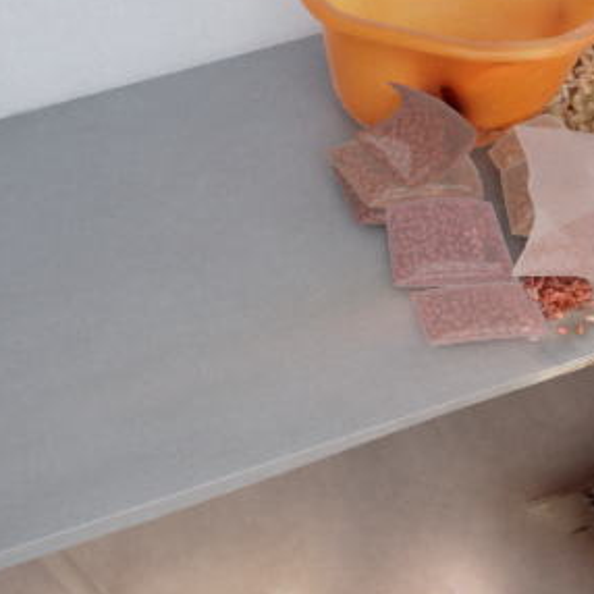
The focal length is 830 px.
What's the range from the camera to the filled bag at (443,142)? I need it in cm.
112.1 centimeters
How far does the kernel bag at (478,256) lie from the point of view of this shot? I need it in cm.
108.9 centimeters
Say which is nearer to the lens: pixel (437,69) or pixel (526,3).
pixel (437,69)
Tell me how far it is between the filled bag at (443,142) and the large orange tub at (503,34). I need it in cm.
41.6 centimeters
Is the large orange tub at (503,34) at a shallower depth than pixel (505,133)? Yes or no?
no
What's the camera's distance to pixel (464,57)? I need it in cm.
104.2 centimeters
